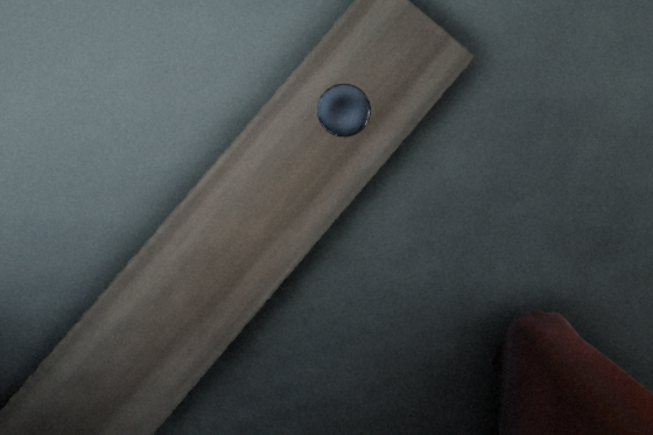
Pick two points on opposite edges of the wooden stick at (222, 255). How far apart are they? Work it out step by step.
Real size ~ 1.8 cm
Edge pixels: (172, 212), (270, 297)
Apparent size = sqrt((270 - 172)**2 + (297 - 212)**2) = 130 px
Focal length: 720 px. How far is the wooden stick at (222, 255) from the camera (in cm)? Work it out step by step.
Depth = focal length * real size / apparent size = 720 * 1.8 / 130 = 10.0 cm
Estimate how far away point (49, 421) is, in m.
0.098
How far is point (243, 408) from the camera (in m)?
0.106
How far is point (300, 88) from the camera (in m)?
0.100
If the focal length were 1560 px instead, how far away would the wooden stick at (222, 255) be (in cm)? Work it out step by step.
Depth = focal length * real size / apparent size = 1560 * 1.8 / 130 = 21.6 cm
